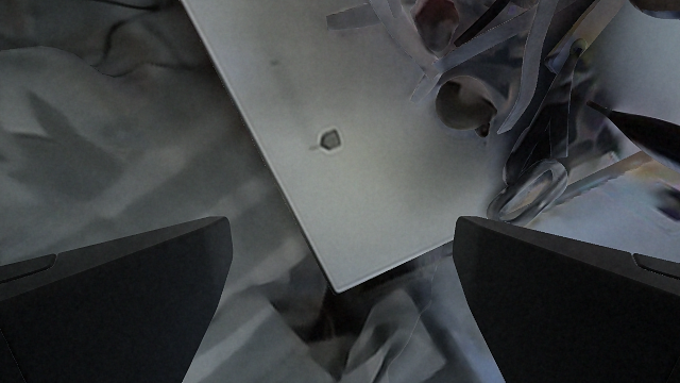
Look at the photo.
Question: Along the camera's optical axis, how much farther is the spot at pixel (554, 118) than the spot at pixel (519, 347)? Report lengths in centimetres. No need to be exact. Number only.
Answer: 17

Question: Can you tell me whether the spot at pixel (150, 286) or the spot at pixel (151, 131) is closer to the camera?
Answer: spot at pixel (150, 286)

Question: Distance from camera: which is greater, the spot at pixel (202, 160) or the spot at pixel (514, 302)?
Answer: spot at pixel (202, 160)

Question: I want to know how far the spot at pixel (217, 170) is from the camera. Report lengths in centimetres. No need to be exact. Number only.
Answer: 32

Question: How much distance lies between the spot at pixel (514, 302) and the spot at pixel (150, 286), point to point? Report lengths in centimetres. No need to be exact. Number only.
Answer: 5

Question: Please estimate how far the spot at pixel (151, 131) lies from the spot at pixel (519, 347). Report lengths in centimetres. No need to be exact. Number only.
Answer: 27

